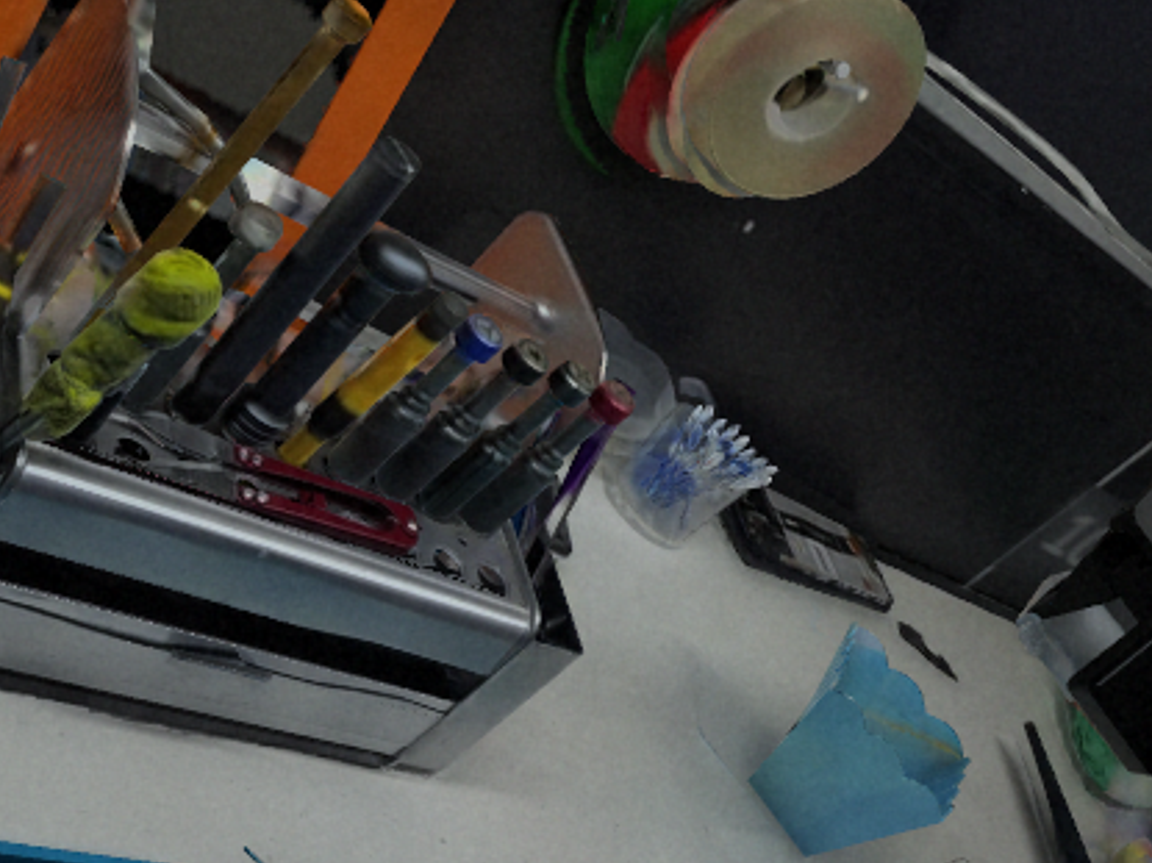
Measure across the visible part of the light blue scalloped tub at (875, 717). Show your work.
Physical span ≈ 9.9 cm
Edges: (777, 820), (923, 700)
Span in the image = √((923 - 777)² + (820 - 700)²) = 189 px
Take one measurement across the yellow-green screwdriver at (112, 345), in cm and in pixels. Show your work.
Physical span ≈ 1.8 cm
Edges: (91, 324), (141, 373)
Span in the image = √((141 - 91)² + (373 - 324)²) = 70 px
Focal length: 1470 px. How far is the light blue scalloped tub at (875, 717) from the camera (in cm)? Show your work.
Depth = focal length · physical span / span in the image = 1470 · 9.9 / 189 = 77.0 cm
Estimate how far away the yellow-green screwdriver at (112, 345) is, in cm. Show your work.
Depth = focal length · physical span / span in the image = 1470 · 1.8 / 70 = 37.8 cm
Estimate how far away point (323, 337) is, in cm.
44.7
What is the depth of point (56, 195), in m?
0.412
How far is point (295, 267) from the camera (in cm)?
42.1
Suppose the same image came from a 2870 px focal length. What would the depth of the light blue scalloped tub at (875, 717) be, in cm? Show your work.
Depth = focal length · physical span / span in the image = 2870 · 9.9 / 189 = 150.3 cm
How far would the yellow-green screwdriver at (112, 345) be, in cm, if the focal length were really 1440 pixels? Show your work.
Depth = focal length · physical span / span in the image = 1440 · 1.8 / 70 = 37.0 cm
